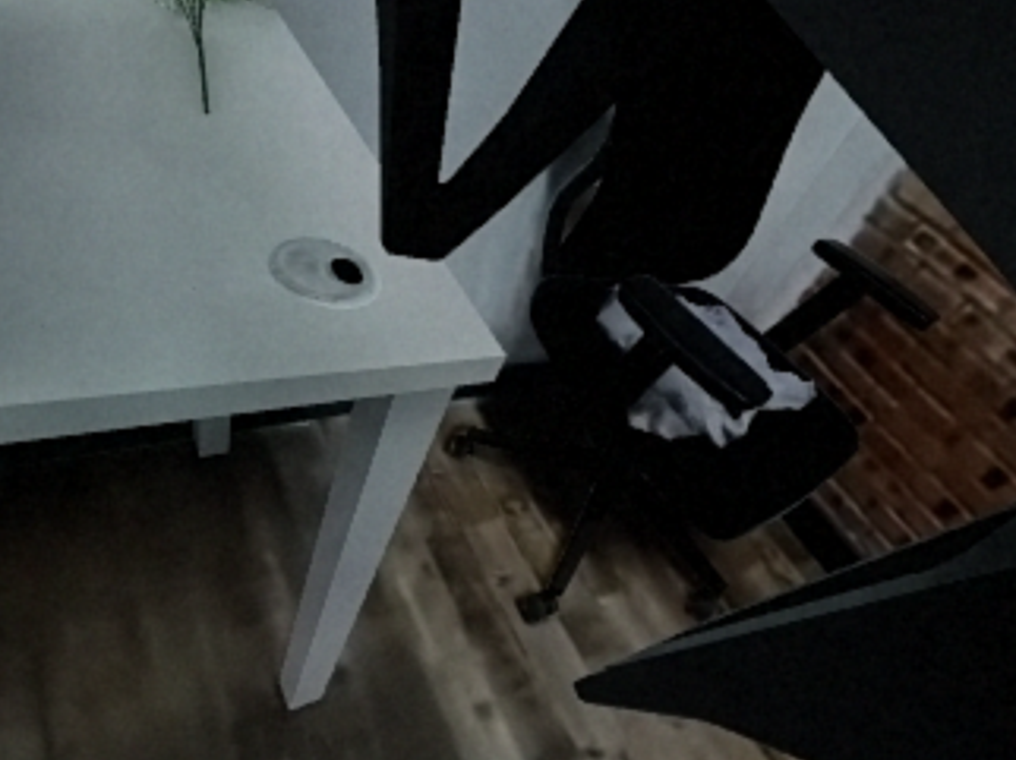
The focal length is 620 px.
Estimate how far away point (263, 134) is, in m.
0.469
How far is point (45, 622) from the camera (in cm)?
87.8
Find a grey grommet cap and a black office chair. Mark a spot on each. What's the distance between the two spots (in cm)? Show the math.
Grey grommet cap: at (298, 266), depth ≈ 38.5 cm
Black office chair: at (705, 184), depth ≈ 105.7 cm
Gap across the image ≈ 57.6 cm
Depth gap = 105.7 − 38.5 = 67.2 cm
Total distance = √(gap across the image² + depth gap²) = √(57.6² + 67.2²) = 88.5 cm
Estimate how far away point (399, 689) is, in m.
1.001
